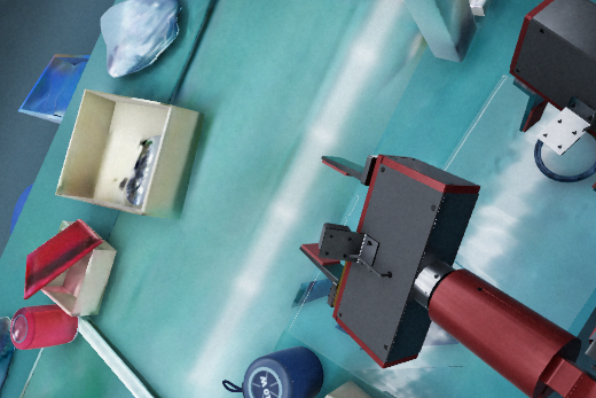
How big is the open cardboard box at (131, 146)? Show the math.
Actual size ≈ 21.2 cm
Endpoints: (117, 209), (142, 100)
Apparent size = √((142 - 117)² + (209 - 100)²) = 112 px
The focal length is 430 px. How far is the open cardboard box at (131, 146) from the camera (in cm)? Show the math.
Distance from the camera = focal length · actual size / apparent size = 430 · 21.2 / 112 = 81.4 cm
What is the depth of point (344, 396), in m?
0.530
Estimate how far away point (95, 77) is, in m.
0.923
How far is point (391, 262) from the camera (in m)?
0.342
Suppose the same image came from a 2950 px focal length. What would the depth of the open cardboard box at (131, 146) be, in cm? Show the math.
Distance from the camera = focal length · actual size / apparent size = 2950 · 21.2 / 112 = 558.4 cm
